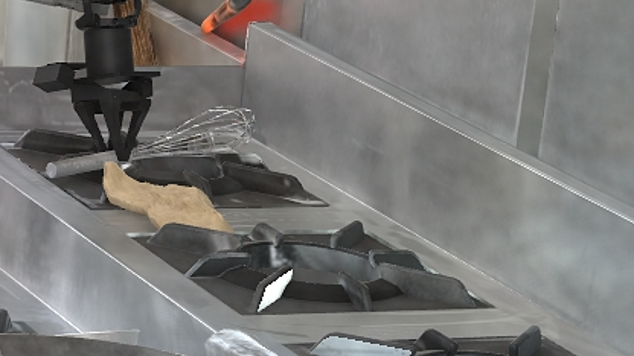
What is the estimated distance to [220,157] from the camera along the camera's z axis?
3906mm

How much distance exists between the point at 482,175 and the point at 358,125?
0.958 feet

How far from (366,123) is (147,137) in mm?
340

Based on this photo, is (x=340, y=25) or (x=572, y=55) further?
(x=340, y=25)

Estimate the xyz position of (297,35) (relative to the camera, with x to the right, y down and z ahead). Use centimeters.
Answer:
(-2.4, -17.8, 407.1)

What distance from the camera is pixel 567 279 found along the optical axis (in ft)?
11.313

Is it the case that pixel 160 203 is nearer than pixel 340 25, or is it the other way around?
pixel 160 203

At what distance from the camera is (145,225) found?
363.8 cm

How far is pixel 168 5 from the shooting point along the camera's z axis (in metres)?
4.423

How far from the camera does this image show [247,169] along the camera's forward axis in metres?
3.838

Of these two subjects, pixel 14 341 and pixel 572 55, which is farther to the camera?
pixel 572 55

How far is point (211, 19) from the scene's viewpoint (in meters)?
4.239

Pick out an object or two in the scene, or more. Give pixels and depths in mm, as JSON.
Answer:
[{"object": "steel whisk", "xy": [63, 169], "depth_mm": 3751}]

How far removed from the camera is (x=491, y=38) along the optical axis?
3.655 meters

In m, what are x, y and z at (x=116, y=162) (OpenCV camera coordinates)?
(-0.234, -0.019, 3.815)

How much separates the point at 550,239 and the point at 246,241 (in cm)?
36.6

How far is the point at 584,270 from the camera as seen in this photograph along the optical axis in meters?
3.419

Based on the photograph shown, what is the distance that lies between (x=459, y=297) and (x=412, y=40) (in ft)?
1.457
